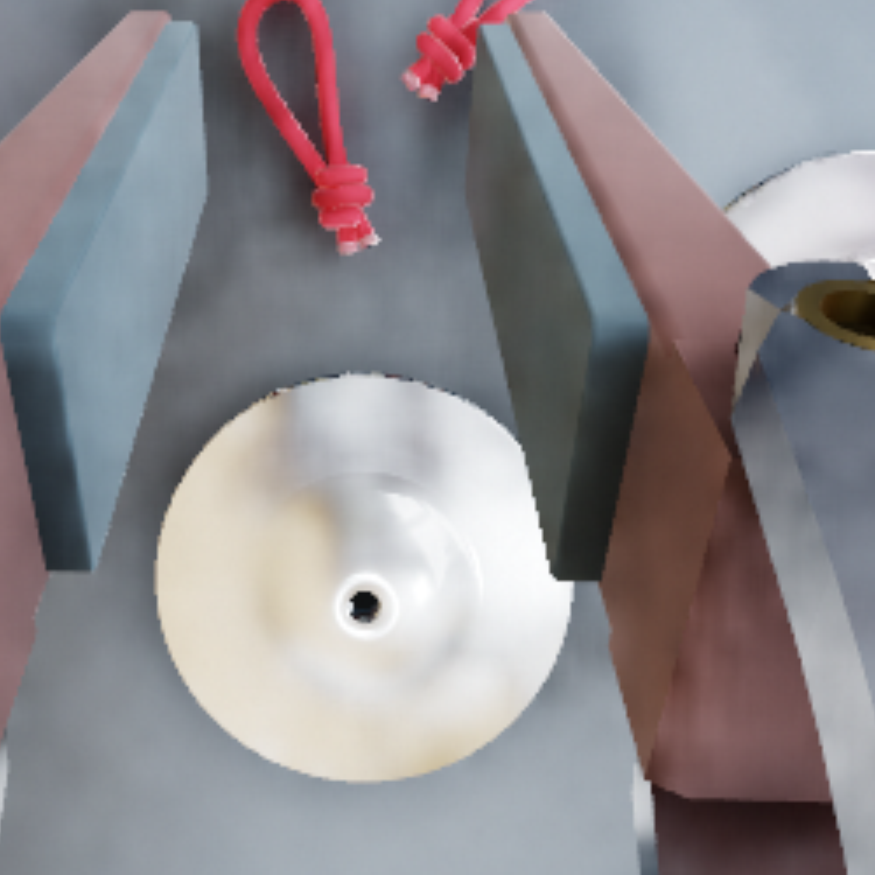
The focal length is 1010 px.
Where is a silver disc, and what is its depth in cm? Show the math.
Location: (463, 582)
Endpoints: (287, 388), (425, 773)
Size in pixels = sqrt((425 - 287)**2 + (773 - 388)**2) = 409 px
Real size ~ 5.3 cm
Distance from the camera = focal length * real size / size in pixels = 1010 * 5.3 / 409 = 13.1 cm
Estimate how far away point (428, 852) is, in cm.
13.6
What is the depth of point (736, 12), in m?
0.12
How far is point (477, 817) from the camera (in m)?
0.14
